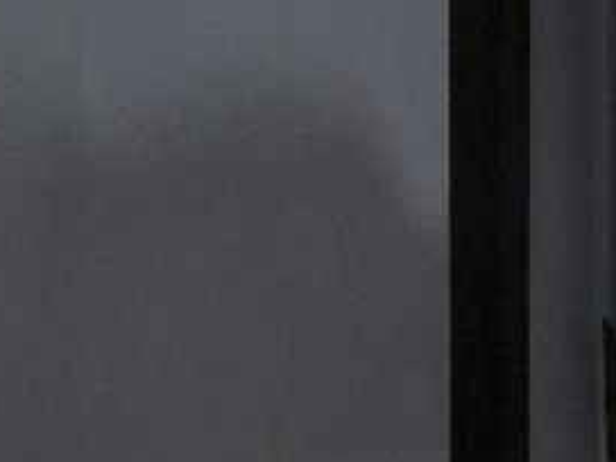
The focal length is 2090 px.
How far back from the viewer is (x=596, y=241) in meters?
0.486

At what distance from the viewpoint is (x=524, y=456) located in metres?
0.179

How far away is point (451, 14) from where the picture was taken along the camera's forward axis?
176 millimetres

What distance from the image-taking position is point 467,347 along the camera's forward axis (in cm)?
17.8

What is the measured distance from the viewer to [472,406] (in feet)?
0.586

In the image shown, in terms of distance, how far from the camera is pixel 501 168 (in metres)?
0.177
